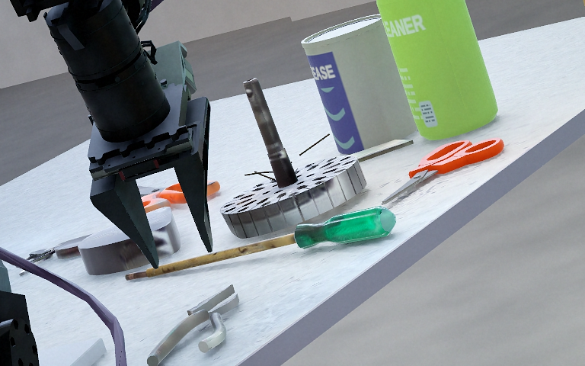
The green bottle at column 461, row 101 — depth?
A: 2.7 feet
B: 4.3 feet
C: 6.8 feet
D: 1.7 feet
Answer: C
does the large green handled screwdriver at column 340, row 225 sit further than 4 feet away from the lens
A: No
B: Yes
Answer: B
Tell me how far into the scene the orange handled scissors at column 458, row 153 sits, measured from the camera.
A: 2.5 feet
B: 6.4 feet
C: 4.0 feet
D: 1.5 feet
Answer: B
